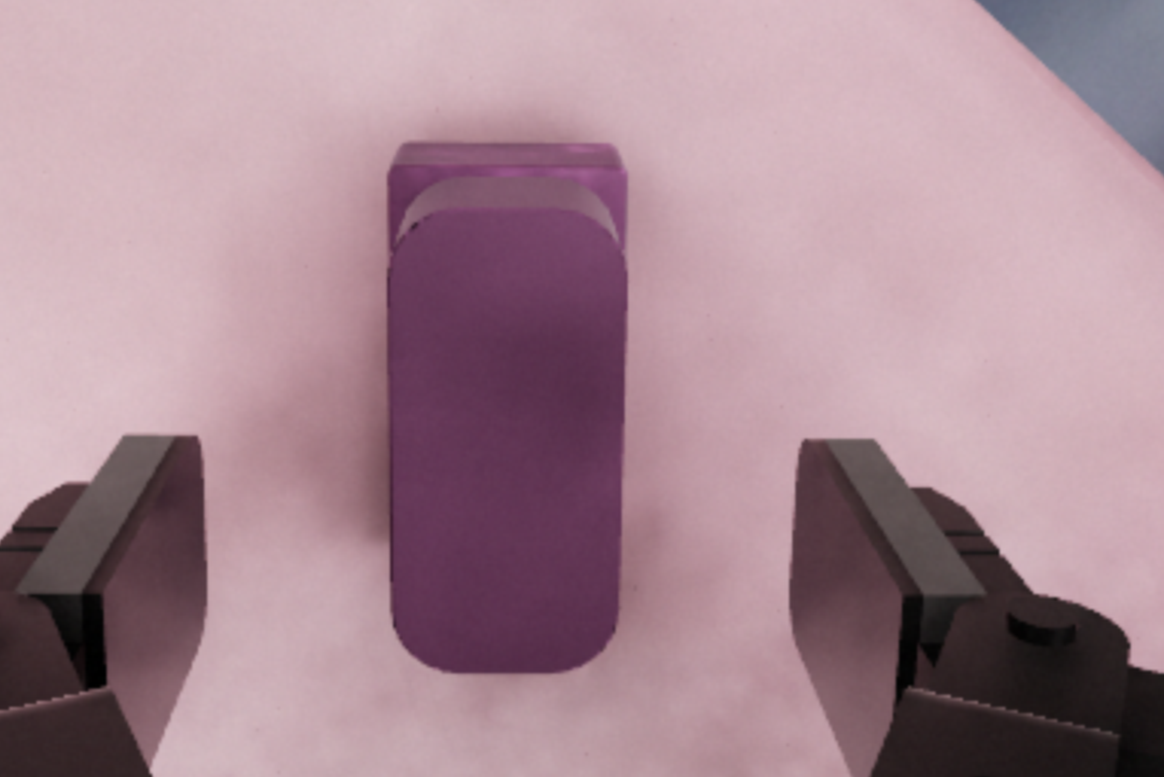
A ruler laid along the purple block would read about 0.068 meters.
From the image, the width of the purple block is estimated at 0.028 meters.
